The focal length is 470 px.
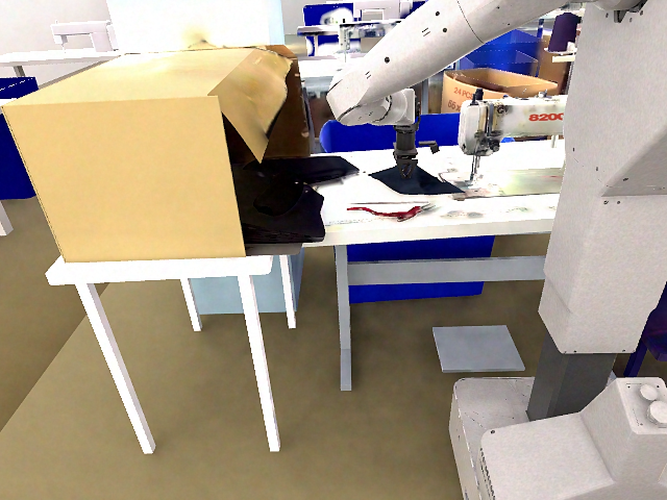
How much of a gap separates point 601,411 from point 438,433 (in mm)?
708

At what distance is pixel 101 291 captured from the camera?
2.386 meters

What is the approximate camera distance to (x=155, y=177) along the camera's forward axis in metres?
1.049

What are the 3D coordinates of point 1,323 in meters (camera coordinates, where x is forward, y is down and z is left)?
(2.200, 0.342, 1.544)

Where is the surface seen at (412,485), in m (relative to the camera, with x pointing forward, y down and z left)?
(1.418, 0.711, -0.238)

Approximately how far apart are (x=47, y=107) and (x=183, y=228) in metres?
0.367

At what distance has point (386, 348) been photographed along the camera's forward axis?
1.928 metres

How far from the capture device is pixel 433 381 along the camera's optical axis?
1763 mm

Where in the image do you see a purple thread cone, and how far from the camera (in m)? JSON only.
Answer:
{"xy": [562, 25], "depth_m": 1.591}

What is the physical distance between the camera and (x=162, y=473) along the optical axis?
1.496 m

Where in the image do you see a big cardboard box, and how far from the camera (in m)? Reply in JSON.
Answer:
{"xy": [120, 142], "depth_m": 1.008}

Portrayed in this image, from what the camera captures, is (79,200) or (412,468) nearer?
(79,200)

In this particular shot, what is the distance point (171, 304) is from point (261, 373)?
1.065m

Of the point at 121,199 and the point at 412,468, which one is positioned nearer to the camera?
the point at 121,199

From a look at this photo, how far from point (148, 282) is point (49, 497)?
3.760ft

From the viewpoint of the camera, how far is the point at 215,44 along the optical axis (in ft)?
5.175

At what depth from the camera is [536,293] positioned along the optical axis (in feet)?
7.189

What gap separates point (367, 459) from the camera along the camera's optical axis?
1.500 m

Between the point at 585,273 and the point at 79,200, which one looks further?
the point at 79,200
